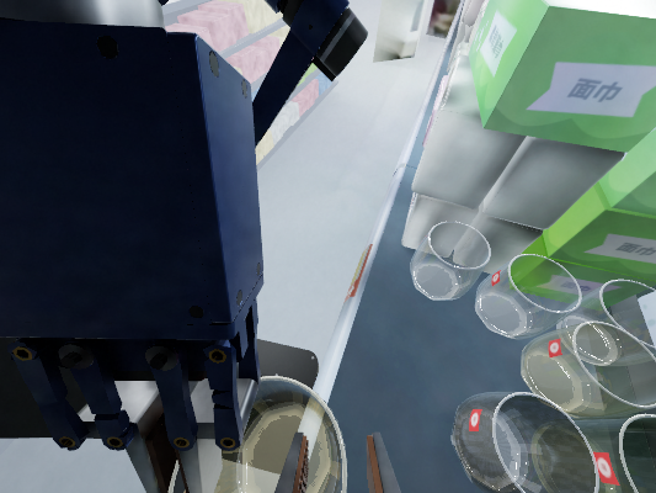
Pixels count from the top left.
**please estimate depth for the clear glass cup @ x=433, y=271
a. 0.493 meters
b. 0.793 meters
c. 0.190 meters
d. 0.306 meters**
d

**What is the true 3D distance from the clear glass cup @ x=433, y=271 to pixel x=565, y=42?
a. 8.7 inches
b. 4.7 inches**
a

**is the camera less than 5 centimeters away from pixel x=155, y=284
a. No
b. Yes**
a

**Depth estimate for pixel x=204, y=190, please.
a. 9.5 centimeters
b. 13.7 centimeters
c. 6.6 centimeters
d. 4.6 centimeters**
c

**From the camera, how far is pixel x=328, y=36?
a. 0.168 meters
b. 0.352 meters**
b

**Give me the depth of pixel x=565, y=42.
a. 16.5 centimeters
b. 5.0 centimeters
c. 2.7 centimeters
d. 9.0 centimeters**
a

